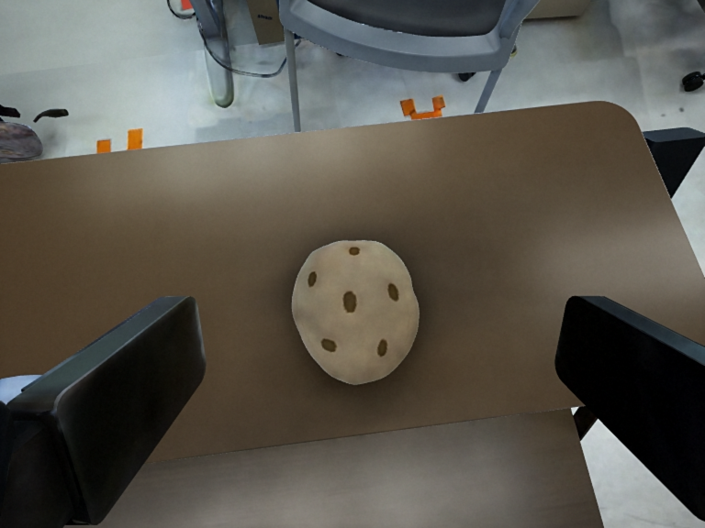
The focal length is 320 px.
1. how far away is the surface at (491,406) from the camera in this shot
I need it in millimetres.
Roughly 133 mm
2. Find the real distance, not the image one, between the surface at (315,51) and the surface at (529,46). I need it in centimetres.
Roughly 82.5 cm
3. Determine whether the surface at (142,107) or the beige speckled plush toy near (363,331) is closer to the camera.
The beige speckled plush toy near (363,331)
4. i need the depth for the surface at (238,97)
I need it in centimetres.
Roughly 118.3 cm
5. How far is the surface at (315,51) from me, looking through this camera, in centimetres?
Roughly 124.1 cm
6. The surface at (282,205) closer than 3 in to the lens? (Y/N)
N
